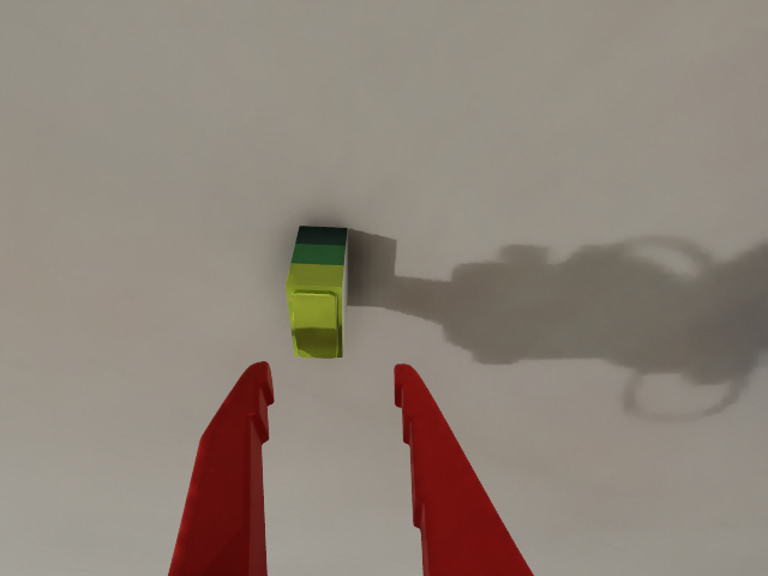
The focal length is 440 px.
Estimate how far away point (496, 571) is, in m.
0.078
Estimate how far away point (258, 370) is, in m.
0.117
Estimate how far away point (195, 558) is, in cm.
8.1
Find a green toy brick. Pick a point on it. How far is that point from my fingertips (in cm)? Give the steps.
Where the fingertips would meet: pixel (336, 369), depth ≈ 12.4 cm
Green toy brick: pixel (315, 281), depth ≈ 12.5 cm
Forward = object depth - fingertip depth = 12.5 - 12.4 = 0.1 cm
Right of the fingertips ≈ -0.6 cm
Down from the fingertips ≈ -2.5 cm
Straight-line distance = √(forward² + right² + down²) = √(0.1² + (-0.6)² + (-2.5)²) = 2.6 cm
